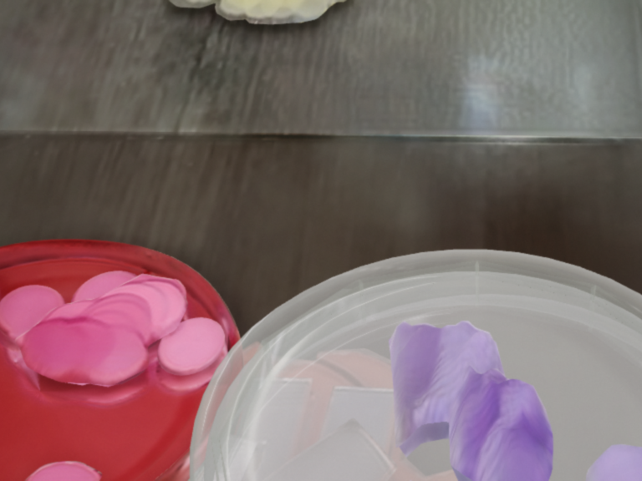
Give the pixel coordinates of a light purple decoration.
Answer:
[430,397]

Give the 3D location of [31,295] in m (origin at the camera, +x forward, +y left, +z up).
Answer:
(0.407, 0.078, -0.015)

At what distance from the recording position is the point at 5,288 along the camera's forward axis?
16.30 inches

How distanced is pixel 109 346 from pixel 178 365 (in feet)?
0.062

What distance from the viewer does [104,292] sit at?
1.330 ft

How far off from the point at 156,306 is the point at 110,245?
32 millimetres

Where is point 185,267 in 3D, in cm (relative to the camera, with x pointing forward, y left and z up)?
(40.7, 3.7, -0.7)

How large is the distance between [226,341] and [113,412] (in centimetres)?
3.5

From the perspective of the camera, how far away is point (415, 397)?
10.23 inches

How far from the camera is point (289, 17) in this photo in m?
0.490

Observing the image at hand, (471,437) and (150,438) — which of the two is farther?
(150,438)

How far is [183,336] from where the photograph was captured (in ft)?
1.280

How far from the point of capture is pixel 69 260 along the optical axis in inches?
16.53

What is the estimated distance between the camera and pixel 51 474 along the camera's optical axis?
0.360 m

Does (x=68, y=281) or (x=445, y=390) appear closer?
(x=445, y=390)

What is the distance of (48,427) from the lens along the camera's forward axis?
377mm

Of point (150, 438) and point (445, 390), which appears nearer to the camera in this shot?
point (445, 390)
